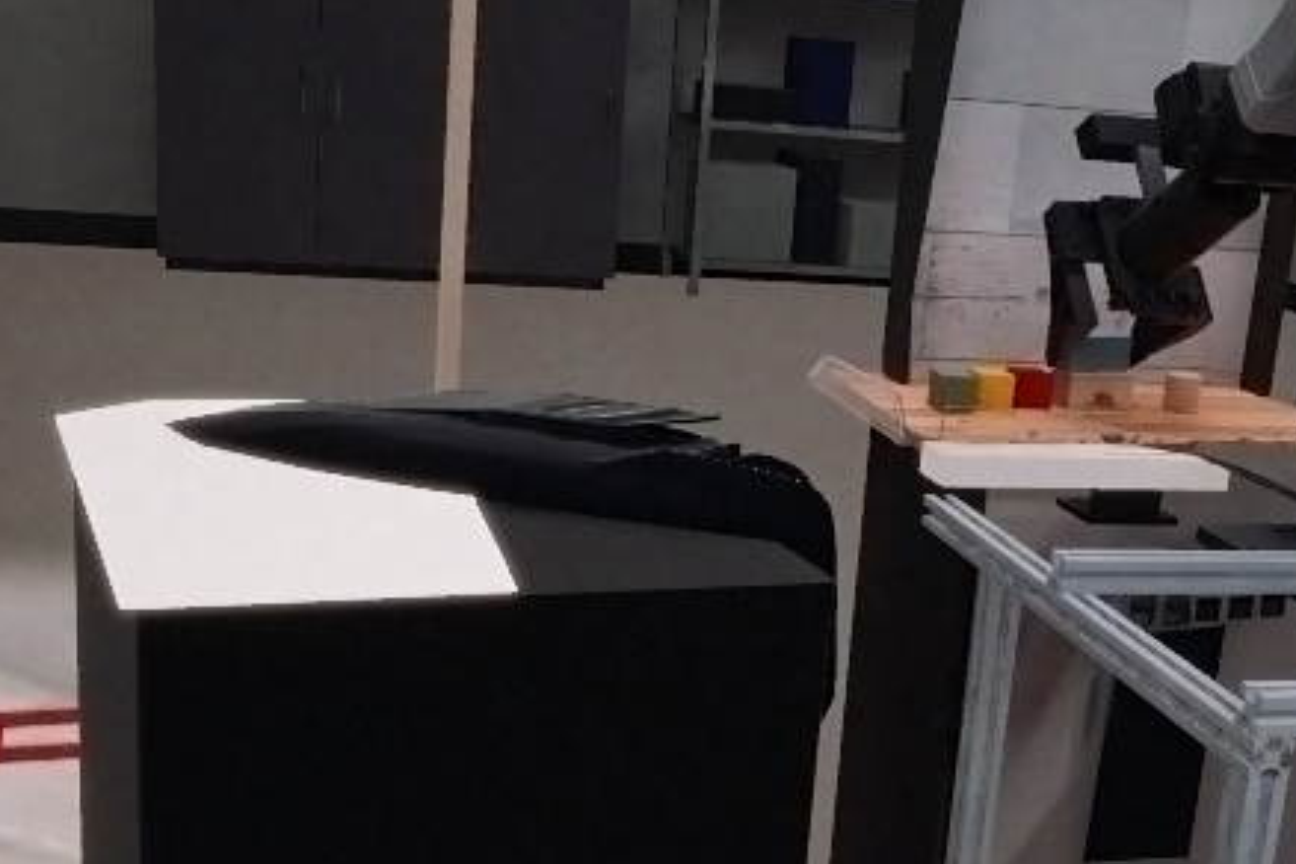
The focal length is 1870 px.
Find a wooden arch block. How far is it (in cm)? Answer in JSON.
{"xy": [1122, 389], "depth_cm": 150.2}
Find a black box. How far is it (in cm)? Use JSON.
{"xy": [406, 829], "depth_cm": 107.2}
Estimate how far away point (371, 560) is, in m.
1.082
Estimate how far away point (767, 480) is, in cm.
123.4
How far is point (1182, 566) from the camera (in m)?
1.025
